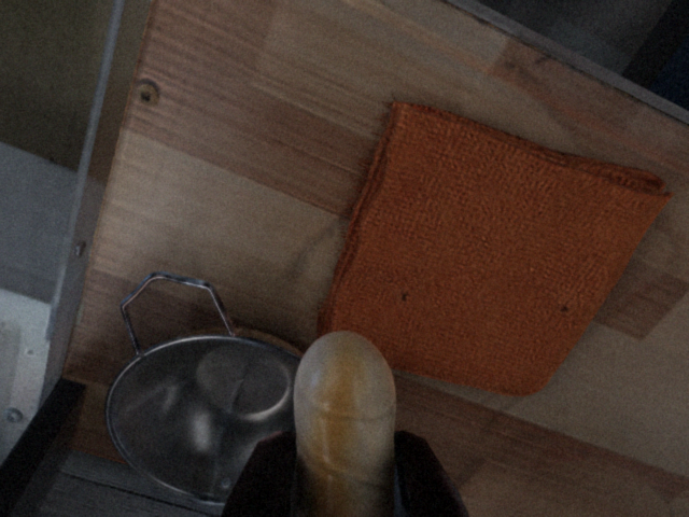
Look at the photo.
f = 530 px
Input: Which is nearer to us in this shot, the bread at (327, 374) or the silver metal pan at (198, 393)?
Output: bread
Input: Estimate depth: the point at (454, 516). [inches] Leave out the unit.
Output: 5.0
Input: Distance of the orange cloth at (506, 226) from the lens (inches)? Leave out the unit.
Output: 7.4
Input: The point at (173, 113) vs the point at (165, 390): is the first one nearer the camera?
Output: yes
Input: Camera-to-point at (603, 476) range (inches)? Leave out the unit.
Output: 10.4
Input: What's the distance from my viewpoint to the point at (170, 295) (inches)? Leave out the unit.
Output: 8.3
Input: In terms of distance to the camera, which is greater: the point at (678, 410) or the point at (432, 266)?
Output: point at (678, 410)
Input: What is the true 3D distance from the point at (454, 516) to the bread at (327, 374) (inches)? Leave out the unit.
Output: 1.8
